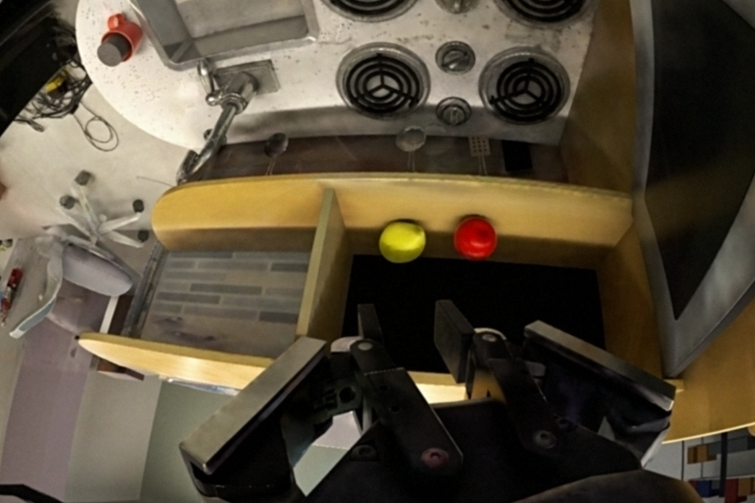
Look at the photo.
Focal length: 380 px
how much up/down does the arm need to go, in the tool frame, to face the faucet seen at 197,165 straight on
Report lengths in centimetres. up 6.7 cm
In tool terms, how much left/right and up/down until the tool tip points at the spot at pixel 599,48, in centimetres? right 29.1 cm and up 23.6 cm
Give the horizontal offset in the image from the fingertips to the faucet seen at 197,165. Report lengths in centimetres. left 19.4 cm
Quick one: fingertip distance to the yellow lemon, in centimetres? 20.5 cm
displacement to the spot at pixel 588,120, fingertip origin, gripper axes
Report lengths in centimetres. right 30.3 cm, up 14.4 cm and forward 27.4 cm
